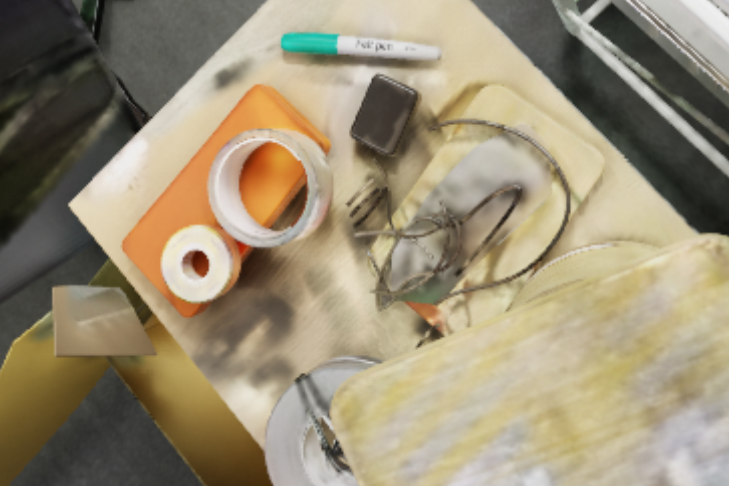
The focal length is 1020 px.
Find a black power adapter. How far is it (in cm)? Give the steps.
Position in the image: (376, 113)
Endpoints: (371, 148), (399, 82)
Size in the image = √((399 − 371)² + (148 − 82)²) = 72 px
Actual size ≈ 5.9 cm
Distance = focal length × actual size ÷ size in the image = 1020 × 5.9 ÷ 72 = 83.6 cm
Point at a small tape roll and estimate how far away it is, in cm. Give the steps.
Position in the image: (175, 252)
Endpoints: (160, 264), (240, 264)
Size in the image = 240 − 160 = 80 px
Actual size ≈ 6.9 cm
Distance = focal length × actual size ÷ size in the image = 1020 × 6.9 ÷ 80 = 88.0 cm
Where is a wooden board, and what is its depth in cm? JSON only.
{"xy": [685, 346], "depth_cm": 51.6}
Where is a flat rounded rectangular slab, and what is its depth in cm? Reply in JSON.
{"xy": [458, 181], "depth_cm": 83.0}
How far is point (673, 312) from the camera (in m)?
0.518
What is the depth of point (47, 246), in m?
1.498
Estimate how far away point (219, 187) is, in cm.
83.5
